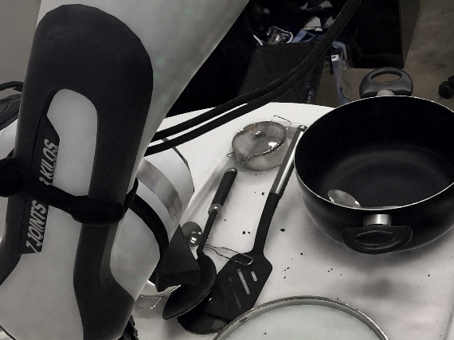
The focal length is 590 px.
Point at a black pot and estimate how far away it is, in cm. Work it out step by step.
Location: (428, 154)
Opposite edges: (321, 229), (453, 111)
Size in the image = √((453 - 321)² + (229 - 111)²) = 177 px
True size ≈ 25.9 cm
Depth = focal length · true size / size in the image = 590 · 25.9 / 177 = 86.3 cm
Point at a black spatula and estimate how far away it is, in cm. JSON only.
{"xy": [275, 192], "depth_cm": 86.1}
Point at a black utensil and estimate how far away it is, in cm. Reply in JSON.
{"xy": [171, 310], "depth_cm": 78.7}
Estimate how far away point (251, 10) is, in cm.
230.8
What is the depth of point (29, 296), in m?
0.36
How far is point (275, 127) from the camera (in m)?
1.01
